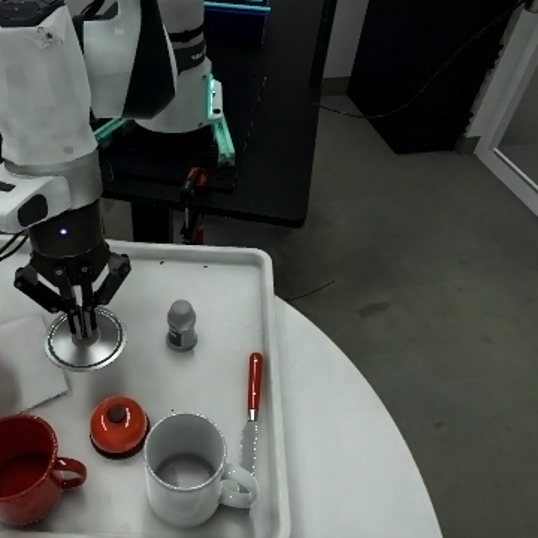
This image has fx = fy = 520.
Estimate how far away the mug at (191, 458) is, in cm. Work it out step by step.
Physical size ≈ 11.6 cm
Edge pixels: (176, 412), (211, 515)
Apparent size = √((211 − 176)² + (515 − 412)²) = 109 px
Distance from the camera = focal length × physical size / apparent size = 520 × 11.6 / 109 = 55.3 cm
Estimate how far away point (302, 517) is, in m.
0.561
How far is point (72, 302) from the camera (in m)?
0.572
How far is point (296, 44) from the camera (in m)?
1.306
